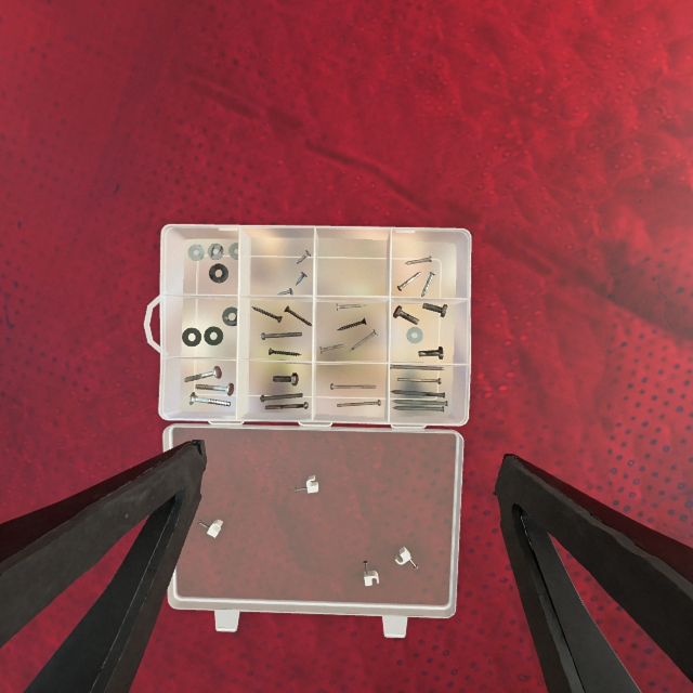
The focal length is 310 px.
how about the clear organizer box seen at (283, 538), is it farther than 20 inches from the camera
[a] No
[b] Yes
[a]
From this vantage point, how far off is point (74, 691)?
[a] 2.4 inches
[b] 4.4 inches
[a]
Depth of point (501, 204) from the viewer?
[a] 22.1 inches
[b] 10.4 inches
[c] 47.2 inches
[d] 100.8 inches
[b]
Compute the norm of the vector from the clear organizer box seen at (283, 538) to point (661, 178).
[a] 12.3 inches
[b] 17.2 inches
[b]
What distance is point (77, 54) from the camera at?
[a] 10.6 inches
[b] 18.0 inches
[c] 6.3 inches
[a]
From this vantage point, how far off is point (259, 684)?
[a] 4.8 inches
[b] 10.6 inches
[b]
